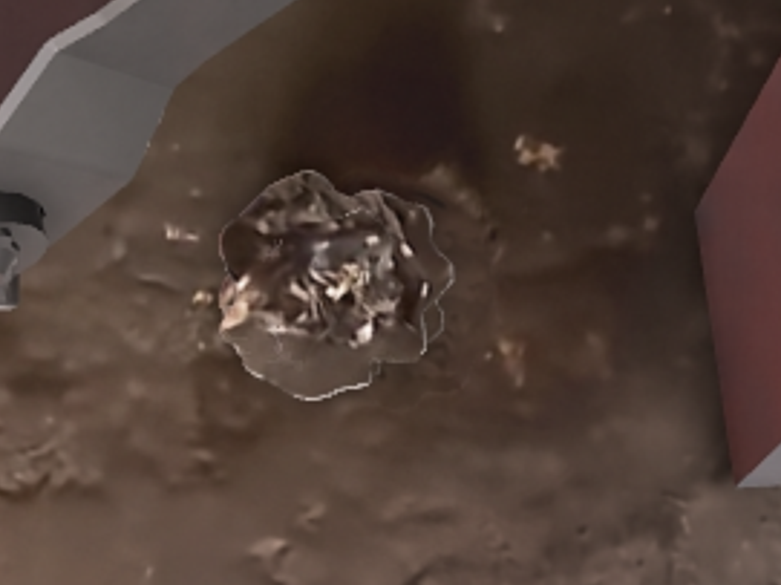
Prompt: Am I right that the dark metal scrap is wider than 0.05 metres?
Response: Yes

